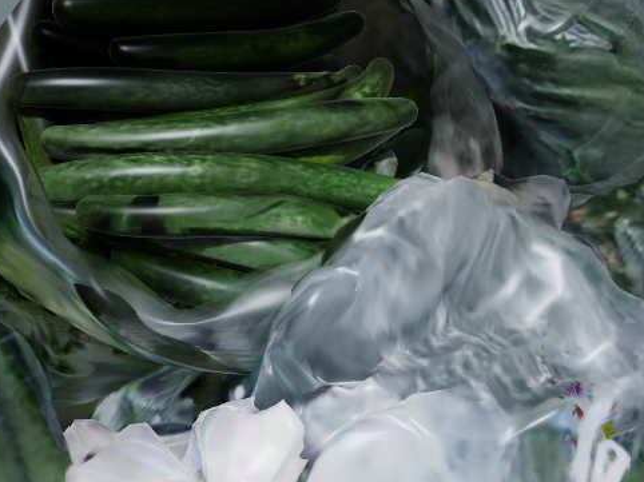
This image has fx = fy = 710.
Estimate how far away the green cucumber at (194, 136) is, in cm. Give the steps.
Actual span: about 31.8 cm
Endpoints: (42, 150), (416, 116)
Apparent span = sqrt((416 - 42)^2 + (150 - 116)^2) = 376 px
Depth = focal length * actual span / apparent span = 710 * 31.8 / 376 = 60.0 cm
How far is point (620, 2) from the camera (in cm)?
87.5
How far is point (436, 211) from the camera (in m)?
0.559
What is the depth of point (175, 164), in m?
0.553
